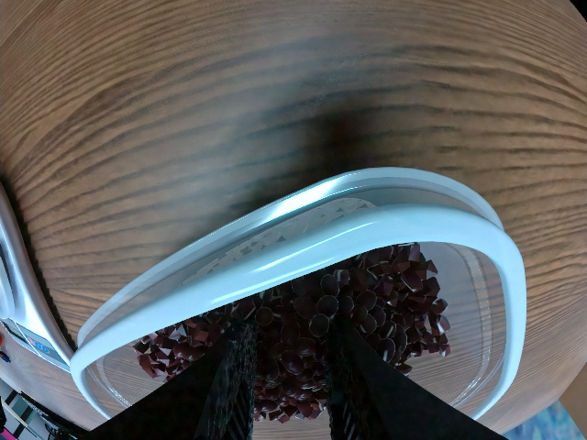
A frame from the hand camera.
Which has the larger distance to the camera, the spot at pixel 66,46 or the clear plastic container @ 261,252?
A. the spot at pixel 66,46
B. the clear plastic container @ 261,252
A
From this vantage point, how far off is the spot at pixel 90,205?
A. 9.7 inches
B. 4.6 inches
C. 6.7 inches
B
distance camera the spot at pixel 138,247
A. 4.9 inches
B. 8.8 inches
A
